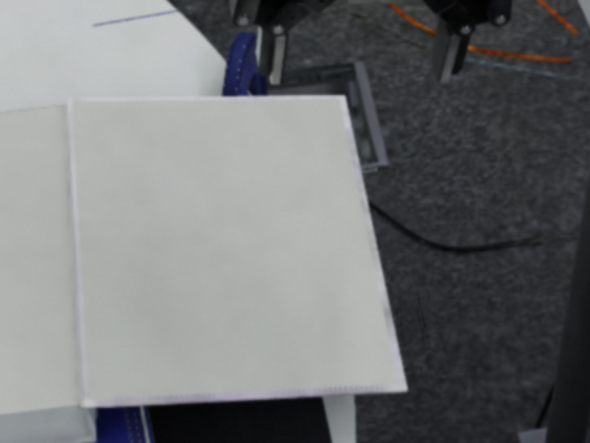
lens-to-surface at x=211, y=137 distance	1.003 metres
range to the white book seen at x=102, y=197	0.961 metres
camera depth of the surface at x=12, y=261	0.932 metres
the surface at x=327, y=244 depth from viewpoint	0.957 metres
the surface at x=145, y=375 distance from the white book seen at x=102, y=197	0.133 metres
